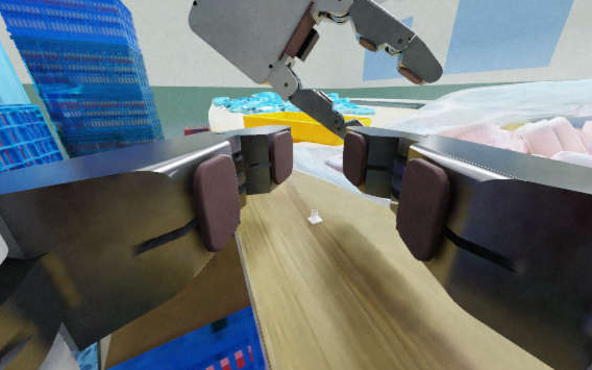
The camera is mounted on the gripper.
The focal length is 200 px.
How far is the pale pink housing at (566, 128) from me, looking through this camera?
171 mm

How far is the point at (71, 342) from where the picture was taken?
47 mm

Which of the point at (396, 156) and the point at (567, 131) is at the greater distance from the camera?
the point at (567, 131)

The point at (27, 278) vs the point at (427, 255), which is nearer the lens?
the point at (27, 278)

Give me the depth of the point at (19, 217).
36 mm

